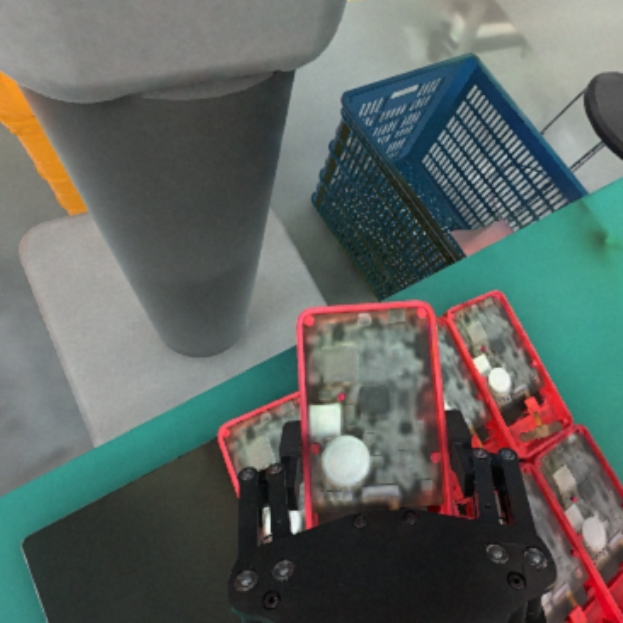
Give me the range from the camera to the payment terminal seen at [513, 400].
1. 18.1 centimeters
2. 31.6 centimeters
2.
Give me the range from the camera to the blue crate seen at [446, 104].
1. 82.6 centimeters
2. 56.2 centimeters
3. 178.0 centimeters
4. 121.2 centimeters
4.
Am I right that the blue crate seen at [446, 104] is wider than 50 centimeters?
1. Yes
2. No
1.
What would the payment terminal seen at [513, 400] measure tip to tip?
1. 32.4 centimeters
2. 12.4 centimeters
3. 7.7 centimeters
4. 20.1 centimeters
2.
